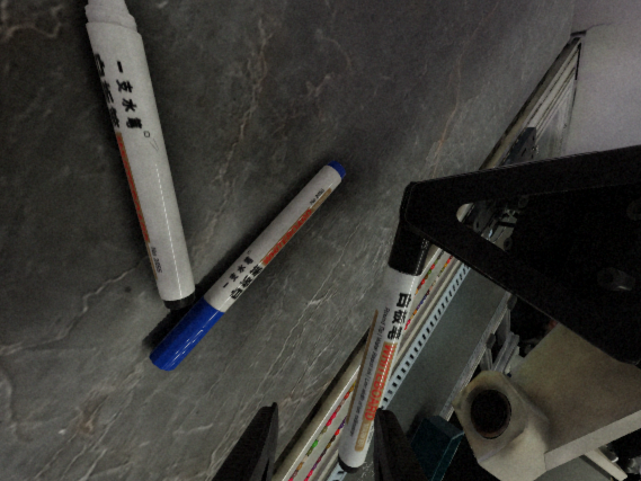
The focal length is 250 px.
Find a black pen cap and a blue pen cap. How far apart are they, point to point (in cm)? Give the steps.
Black pen cap: pixel (402, 257), depth ≈ 9.6 cm
Blue pen cap: pixel (162, 354), depth ≈ 11.6 cm
Offset in the image plane ≈ 11.4 cm
Depth offset = 11.6 − 9.6 = 2.0 cm
Distance = √(offset in the image plane² + depth offset²) = √(11.4² + 2.0²) = 11.6 cm
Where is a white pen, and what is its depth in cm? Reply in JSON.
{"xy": [124, 69], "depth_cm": 8.0}
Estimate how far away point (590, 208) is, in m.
0.086
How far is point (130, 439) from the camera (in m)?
0.130
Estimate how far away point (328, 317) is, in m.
0.205
